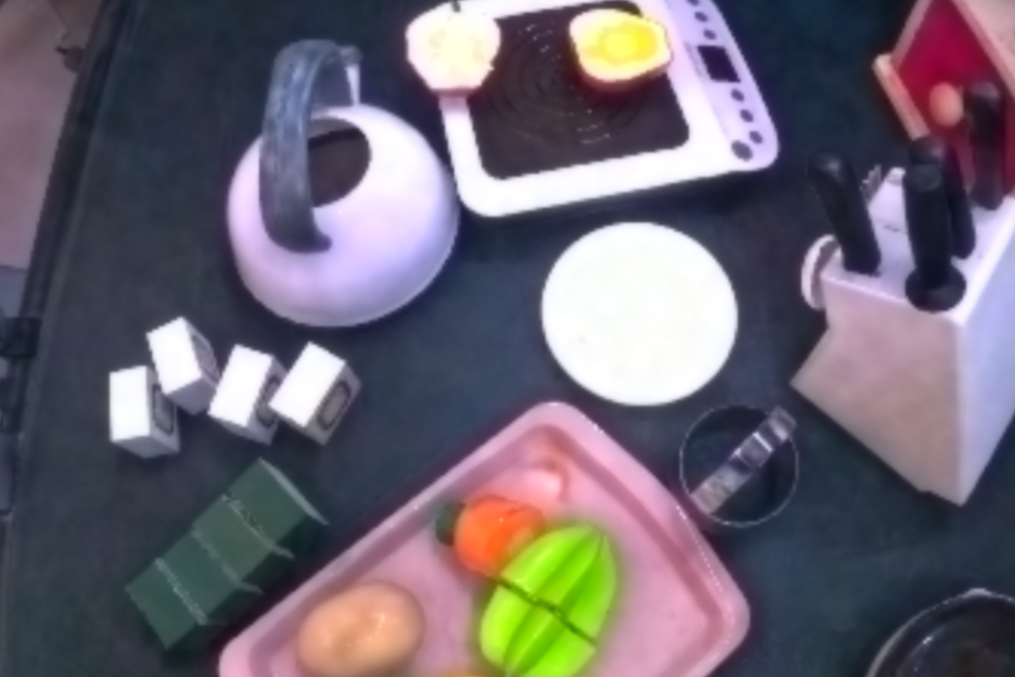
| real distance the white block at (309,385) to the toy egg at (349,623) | 11.1 cm. |
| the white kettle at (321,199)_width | 11.6 cm. |
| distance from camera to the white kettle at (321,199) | 44.6 cm. |
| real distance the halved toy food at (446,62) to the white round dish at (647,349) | 18.2 cm. |
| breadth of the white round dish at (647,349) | 9.9 cm. |
